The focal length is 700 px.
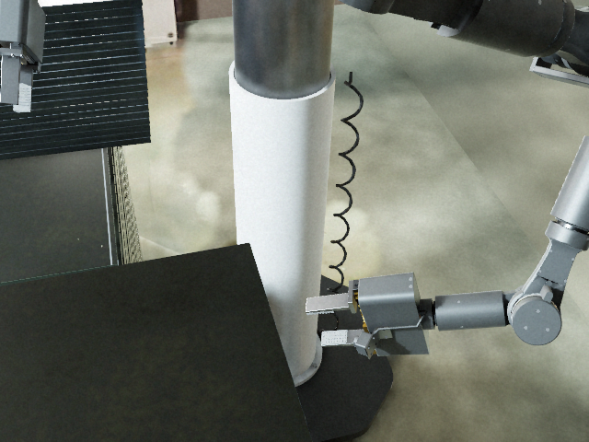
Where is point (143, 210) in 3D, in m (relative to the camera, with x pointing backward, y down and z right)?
(-2.121, -0.032, -0.462)

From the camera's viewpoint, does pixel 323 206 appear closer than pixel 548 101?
Yes

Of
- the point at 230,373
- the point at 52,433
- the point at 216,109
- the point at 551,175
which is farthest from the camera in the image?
the point at 216,109

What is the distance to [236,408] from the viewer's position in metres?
0.942

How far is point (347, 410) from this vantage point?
160.1cm

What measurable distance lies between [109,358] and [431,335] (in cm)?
102.3

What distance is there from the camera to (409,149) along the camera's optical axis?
2373 mm

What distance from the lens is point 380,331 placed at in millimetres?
943

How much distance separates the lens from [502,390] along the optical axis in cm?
168.8

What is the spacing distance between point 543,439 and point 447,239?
2.146 feet

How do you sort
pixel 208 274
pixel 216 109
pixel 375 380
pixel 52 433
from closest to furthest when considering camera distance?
pixel 52 433 → pixel 208 274 → pixel 375 380 → pixel 216 109

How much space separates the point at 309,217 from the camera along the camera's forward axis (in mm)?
1301

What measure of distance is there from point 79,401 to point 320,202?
0.570 m

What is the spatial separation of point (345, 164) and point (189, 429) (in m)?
1.496

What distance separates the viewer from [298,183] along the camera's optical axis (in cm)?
122.6

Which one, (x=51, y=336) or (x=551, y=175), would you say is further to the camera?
(x=551, y=175)

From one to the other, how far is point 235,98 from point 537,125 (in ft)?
5.477

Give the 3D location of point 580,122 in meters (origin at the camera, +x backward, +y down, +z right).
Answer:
(-2.517, -0.355, 1.034)

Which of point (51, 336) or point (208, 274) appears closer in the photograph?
point (51, 336)

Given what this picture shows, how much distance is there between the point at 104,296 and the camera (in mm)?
1079

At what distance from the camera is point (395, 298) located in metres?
0.893

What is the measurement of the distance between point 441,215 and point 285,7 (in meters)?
1.260

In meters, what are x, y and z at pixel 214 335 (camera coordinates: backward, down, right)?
(-1.029, 0.170, -0.118)
